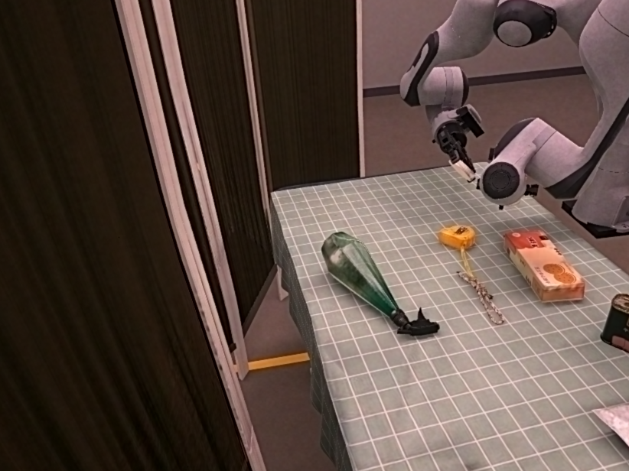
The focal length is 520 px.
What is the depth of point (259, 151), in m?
1.965
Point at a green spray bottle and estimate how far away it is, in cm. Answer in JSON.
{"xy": [357, 262], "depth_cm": 109.3}
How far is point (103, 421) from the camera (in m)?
0.639
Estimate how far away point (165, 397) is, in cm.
76.8
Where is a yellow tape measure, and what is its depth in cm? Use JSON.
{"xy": [464, 238], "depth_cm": 124.3}
